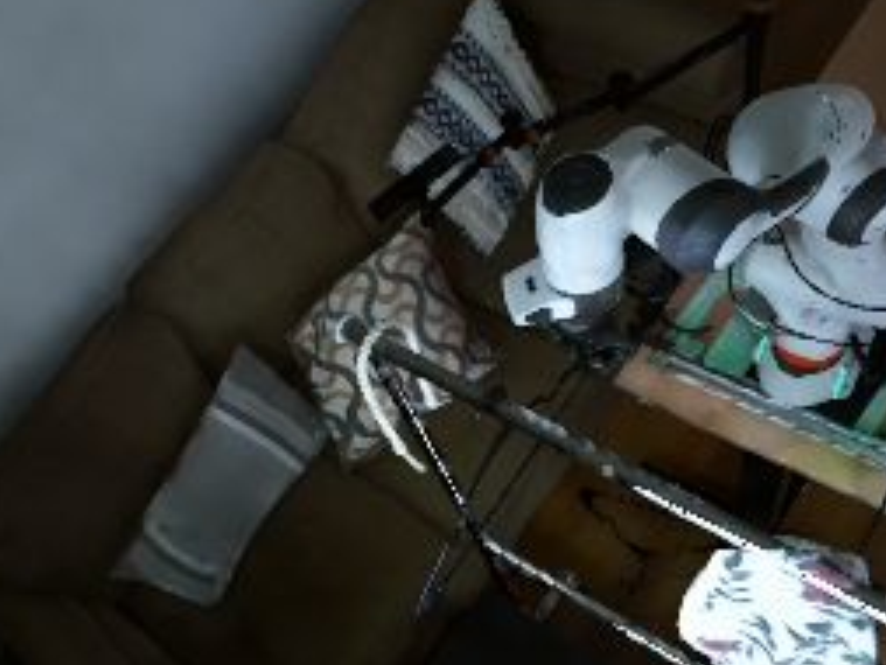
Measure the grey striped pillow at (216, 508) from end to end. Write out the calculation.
Physical span ~ 58.0 cm
Edge pixels: (169, 591), (287, 385)
Span in the image = sqrt((287 - 169)**2 + (591 - 385)**2) = 237 px
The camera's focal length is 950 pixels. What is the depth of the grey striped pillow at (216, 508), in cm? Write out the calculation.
Distance from the camera = focal length * physical span / span in the image = 950 * 58.0 / 237 = 232.5 cm
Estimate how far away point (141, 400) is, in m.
2.272
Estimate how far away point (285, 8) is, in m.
2.545
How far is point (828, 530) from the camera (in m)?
2.395
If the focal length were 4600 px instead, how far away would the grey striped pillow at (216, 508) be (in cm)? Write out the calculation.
Distance from the camera = focal length * physical span / span in the image = 4600 * 58.0 / 237 = 1125.7 cm
